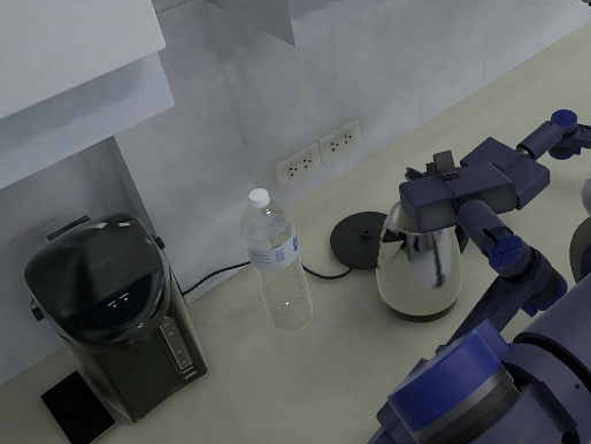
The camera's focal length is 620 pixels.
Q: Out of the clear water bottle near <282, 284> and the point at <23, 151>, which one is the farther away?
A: the clear water bottle near <282, 284>
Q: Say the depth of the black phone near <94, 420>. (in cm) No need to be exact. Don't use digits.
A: one hundred eleven centimetres
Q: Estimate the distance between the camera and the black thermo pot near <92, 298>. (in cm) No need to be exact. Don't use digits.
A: ninety-two centimetres
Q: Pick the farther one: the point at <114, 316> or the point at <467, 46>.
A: the point at <467, 46>
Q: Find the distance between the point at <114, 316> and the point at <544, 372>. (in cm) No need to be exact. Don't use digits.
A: sixty-four centimetres
